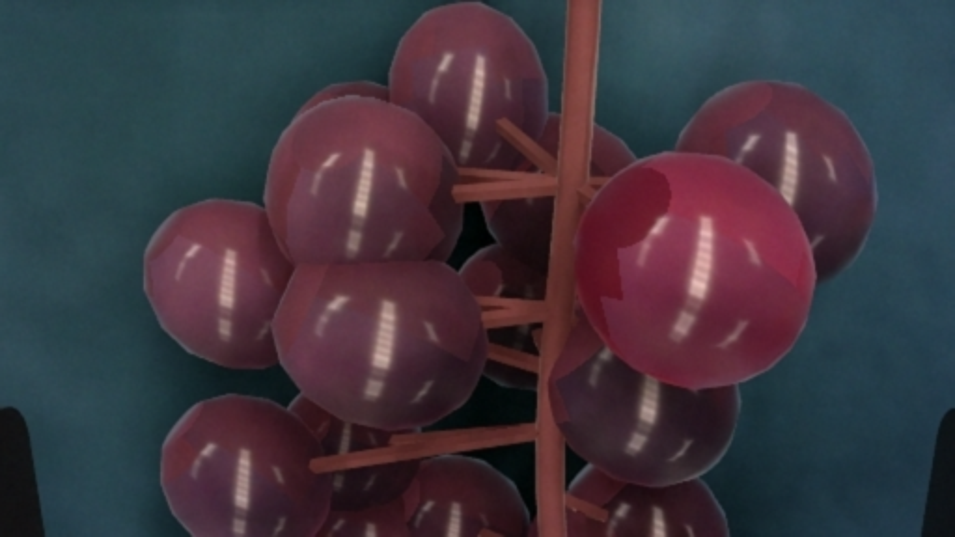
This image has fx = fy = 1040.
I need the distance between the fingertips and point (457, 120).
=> 3.5 centimeters
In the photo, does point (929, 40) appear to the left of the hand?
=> no
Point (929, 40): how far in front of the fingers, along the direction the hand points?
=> 3.4 centimeters
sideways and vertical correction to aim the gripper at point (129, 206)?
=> 4.2 centimeters to the left, then 1.8 centimeters up
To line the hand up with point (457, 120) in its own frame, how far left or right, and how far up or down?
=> 0.2 centimeters to the left, then 3.2 centimeters up
